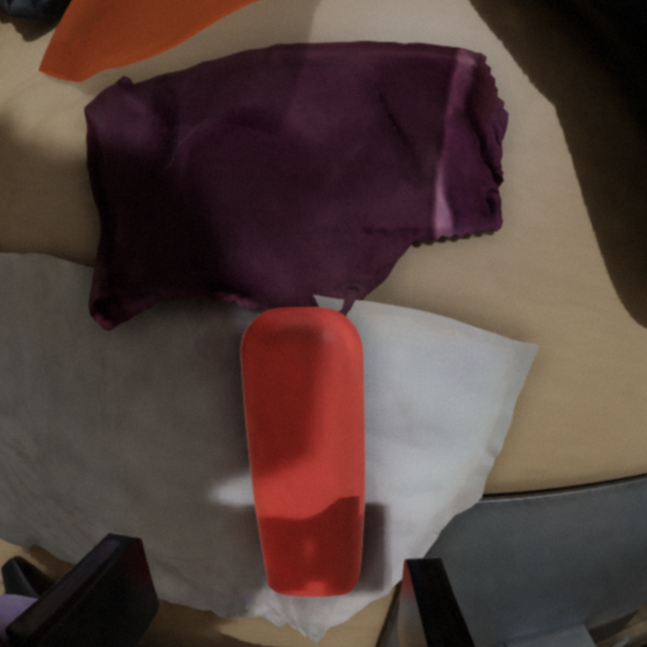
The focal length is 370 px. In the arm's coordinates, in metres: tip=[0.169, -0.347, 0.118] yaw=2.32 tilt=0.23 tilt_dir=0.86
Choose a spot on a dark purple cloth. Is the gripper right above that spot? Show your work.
Dark purple cloth: at (224, 140)
Where the gripper would land: (287, 471)
Gap right in the image ≈ -0.016 m
Gap up in the image ≈ 0.097 m
Image right, in the arm's axes = (cos(yaw), sin(yaw)) = (cos(2.32), sin(2.32)) = (-0.681, 0.732)
Image up, in the arm's axes = (-sin(yaw), cos(yaw)) = (-0.732, -0.681)
Move = gap right × image right + gap up × image up = -0.016 × (-0.681, 0.732) + 0.097 × (-0.732, -0.681) = (-0.060, -0.078) m
Goal = tip + move = (0.169, -0.347) + (-0.060, -0.078) = (0.109, -0.425) m
Length of the move = √((-0.060)² + (-0.078)²) = 0.098 m
Lined up (within 0.02 m)? 0.098 ≥ 0.02, so no
